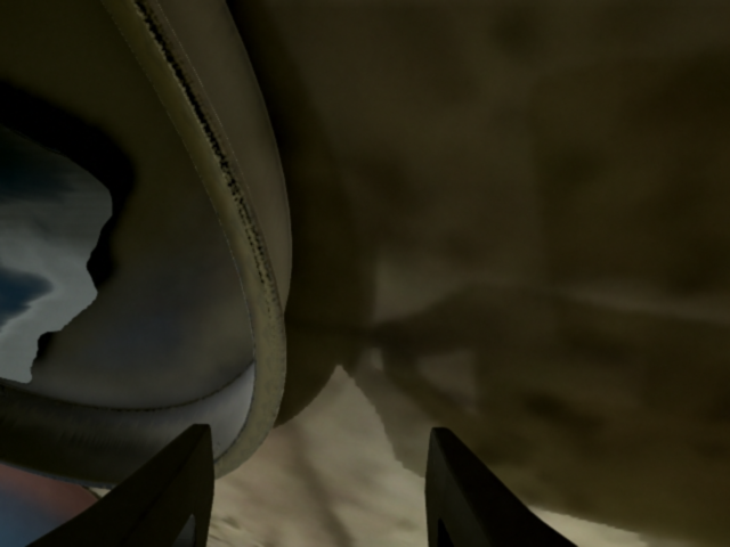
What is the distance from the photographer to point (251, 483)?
0.24 m

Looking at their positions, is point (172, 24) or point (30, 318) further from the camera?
point (30, 318)

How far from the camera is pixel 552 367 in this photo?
13.9 cm

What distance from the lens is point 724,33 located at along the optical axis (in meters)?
0.08

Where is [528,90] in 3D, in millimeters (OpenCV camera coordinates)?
(23, -26, 96)

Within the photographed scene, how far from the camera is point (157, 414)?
0.22 meters

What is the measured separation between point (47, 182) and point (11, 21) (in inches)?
1.22

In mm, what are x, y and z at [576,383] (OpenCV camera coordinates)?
(44, 23, 140)

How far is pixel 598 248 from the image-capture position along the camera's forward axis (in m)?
0.11

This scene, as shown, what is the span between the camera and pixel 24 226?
151mm

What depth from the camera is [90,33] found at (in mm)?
113

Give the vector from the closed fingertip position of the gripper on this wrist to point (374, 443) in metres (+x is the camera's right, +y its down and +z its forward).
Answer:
(0.010, 0.017, 0.075)

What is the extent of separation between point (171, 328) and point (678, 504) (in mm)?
132

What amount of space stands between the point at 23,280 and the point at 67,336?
0.137 feet

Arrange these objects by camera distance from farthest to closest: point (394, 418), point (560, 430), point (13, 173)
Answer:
point (394, 418) → point (560, 430) → point (13, 173)

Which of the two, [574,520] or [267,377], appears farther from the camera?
[574,520]

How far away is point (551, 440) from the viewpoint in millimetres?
159

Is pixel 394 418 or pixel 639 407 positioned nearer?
pixel 639 407

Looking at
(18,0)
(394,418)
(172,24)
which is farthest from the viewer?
(394,418)

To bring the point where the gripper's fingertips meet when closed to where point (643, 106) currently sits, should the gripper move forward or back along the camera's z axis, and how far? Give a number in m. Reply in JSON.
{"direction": "back", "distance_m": 0.023}

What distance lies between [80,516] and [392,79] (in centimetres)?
7.2

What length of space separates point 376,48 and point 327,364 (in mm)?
89

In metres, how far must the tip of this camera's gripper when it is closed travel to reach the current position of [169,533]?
0.03

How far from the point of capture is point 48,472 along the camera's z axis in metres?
0.23

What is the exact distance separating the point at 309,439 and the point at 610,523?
86mm

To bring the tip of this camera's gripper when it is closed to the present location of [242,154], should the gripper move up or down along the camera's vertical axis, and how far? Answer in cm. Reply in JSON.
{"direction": "up", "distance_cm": 4.9}

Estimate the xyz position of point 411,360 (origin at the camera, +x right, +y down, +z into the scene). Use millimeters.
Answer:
(11, 20, 155)
